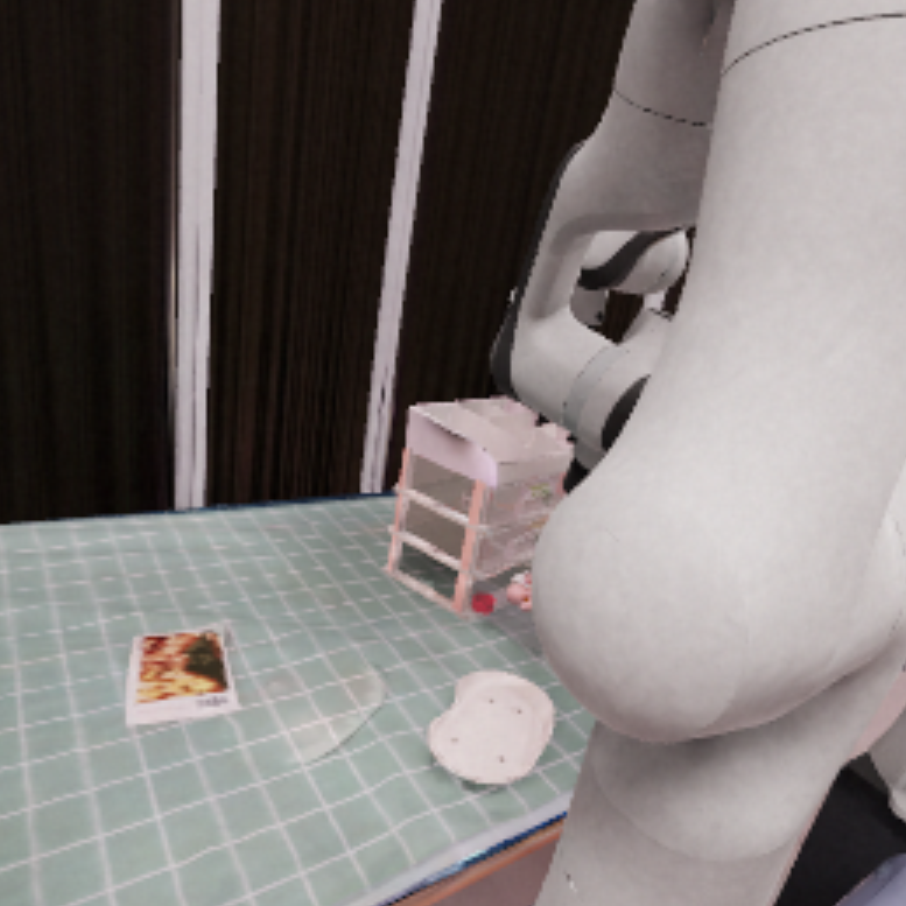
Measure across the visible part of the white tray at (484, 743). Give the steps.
Physical size ≈ 10.5 cm
Opposite edges: (452, 703), (538, 756)
Size in pixels = √((538 − 452)² + (756 − 703)²) = 101 px
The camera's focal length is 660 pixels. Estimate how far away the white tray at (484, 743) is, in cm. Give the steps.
Distance from the camera = focal length × physical size / size in pixels = 660 × 10.5 / 101 = 68.6 cm
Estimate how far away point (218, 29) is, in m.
0.845
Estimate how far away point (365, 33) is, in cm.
121.1
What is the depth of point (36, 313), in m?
0.976
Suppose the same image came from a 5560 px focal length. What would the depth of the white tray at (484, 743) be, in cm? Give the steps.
Distance from the camera = focal length × physical size / size in pixels = 5560 × 10.5 / 101 = 578.0 cm
